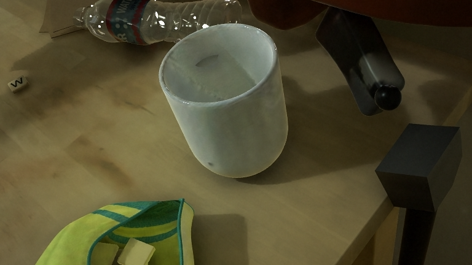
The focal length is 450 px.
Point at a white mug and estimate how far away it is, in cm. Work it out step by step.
Location: (238, 72)
Opposite edges: (212, 25), (234, 177)
Size in the image = sqrt((234 - 212)^2 + (177 - 25)^2) = 154 px
Physical size ≈ 11.2 cm
Depth = focal length * physical size / size in the image = 450 * 11.2 / 154 = 32.7 cm
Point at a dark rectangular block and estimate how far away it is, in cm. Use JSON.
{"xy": [416, 166], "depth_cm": 26.3}
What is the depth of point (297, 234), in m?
0.317
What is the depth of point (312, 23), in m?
0.466
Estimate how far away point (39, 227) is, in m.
0.366
